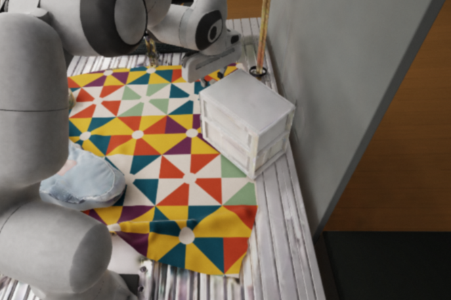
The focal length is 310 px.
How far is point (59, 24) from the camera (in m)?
0.39
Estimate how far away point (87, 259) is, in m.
0.38
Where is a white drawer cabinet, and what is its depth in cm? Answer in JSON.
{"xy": [259, 132], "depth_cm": 76.0}
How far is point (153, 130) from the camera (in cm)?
107.8
